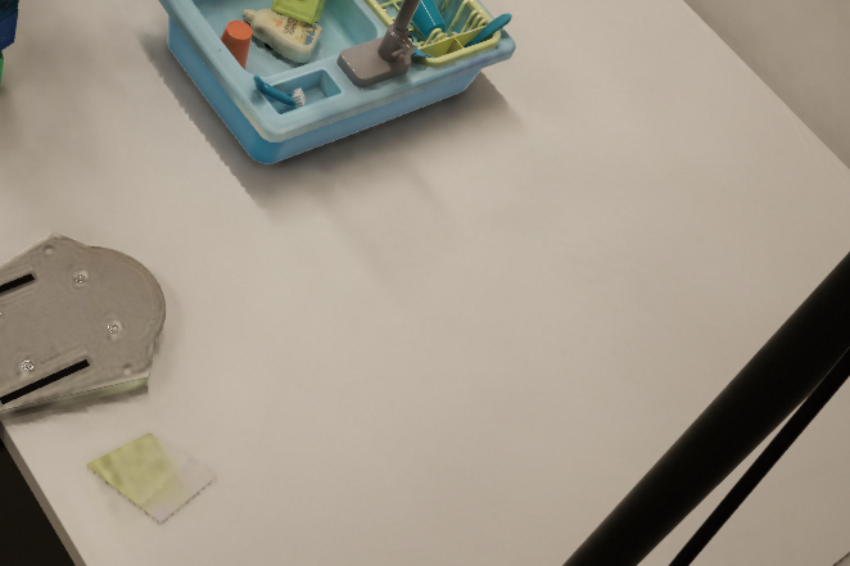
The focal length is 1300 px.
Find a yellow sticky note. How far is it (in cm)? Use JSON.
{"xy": [175, 475], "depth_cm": 124.3}
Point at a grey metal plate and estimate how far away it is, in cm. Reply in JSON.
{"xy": [95, 308], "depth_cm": 130.9}
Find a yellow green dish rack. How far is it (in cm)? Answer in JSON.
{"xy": [439, 46], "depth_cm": 158.9}
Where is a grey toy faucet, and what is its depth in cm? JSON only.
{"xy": [394, 45], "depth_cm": 150.0}
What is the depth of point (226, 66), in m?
1.46
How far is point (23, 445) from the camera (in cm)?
122.0
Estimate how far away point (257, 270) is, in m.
1.42
